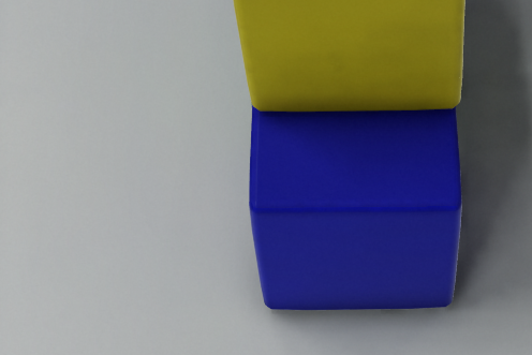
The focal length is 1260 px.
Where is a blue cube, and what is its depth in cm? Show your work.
Location: (309, 183)
Opposite edges: (248, 207), (462, 207)
Apparent span = 462 - 248 = 214 px
True span ≈ 4.8 cm
Depth = focal length × true span / apparent span = 1260 × 4.8 / 214 = 28.3 cm
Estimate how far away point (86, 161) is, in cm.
35.2
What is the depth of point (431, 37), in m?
0.27
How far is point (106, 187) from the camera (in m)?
0.35
